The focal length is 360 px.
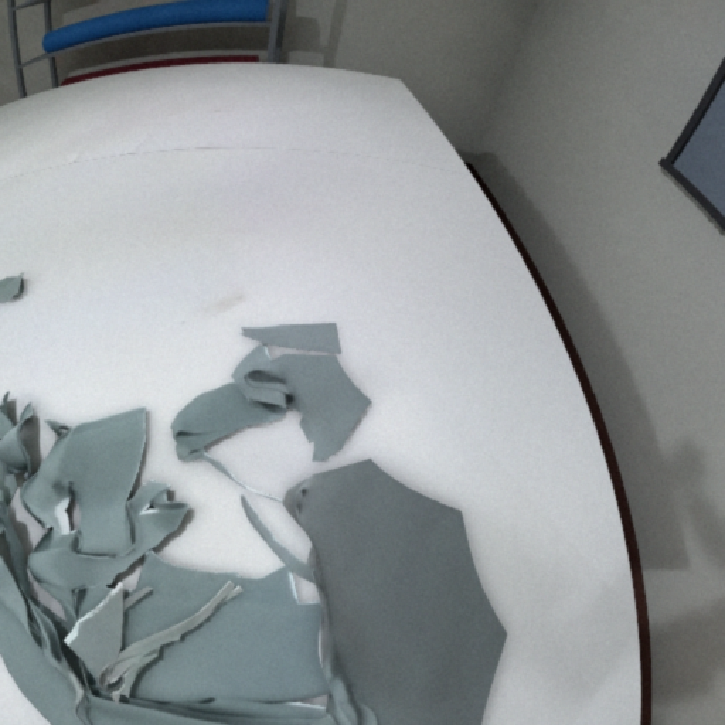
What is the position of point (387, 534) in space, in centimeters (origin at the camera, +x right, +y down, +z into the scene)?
(1.9, 13.5, 25.7)

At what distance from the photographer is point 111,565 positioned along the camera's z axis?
0.676ft

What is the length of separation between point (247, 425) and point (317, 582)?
0.490 ft

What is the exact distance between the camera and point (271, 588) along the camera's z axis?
0.234m

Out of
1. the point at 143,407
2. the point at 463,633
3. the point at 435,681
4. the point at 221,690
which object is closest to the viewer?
the point at 221,690

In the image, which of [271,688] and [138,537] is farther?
[138,537]

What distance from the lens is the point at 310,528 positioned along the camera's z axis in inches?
9.74

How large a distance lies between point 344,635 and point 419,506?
0.413 ft

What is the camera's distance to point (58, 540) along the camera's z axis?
0.195 m

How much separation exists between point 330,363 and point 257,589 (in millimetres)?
222

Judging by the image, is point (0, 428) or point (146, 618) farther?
point (0, 428)

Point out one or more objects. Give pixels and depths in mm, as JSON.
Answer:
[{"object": "narrow grey offcut", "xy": [130, 656], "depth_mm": 162}, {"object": "grey fabric offcut", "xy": [108, 620], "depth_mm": 174}, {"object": "small grey scrap", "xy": [16, 283], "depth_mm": 316}]

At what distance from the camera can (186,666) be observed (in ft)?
0.576

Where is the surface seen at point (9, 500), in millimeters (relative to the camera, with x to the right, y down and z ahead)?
(-338, 132, 201)

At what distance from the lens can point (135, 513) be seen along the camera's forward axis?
23.6cm

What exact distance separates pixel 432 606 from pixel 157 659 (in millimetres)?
220

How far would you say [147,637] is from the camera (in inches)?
7.01

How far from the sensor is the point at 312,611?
0.757 feet
